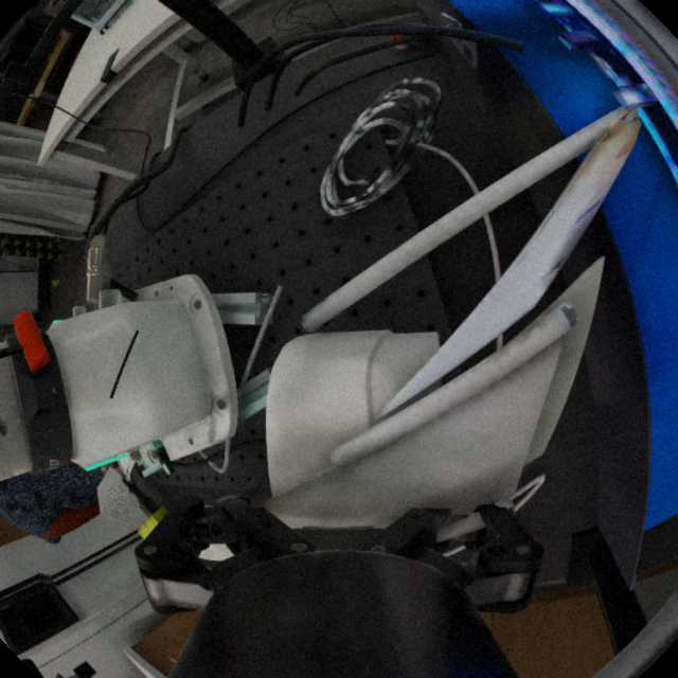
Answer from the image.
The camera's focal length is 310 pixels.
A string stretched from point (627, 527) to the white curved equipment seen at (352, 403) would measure 213 mm.
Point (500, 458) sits 109 mm from the camera.
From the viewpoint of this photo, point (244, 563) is 81 mm away.
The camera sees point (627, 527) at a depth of 116 mm.
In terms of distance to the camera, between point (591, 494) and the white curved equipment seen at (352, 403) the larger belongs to point (591, 494).
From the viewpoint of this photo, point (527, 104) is 118 mm away.
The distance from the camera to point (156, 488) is 377 mm.
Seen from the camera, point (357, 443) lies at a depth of 125 mm.
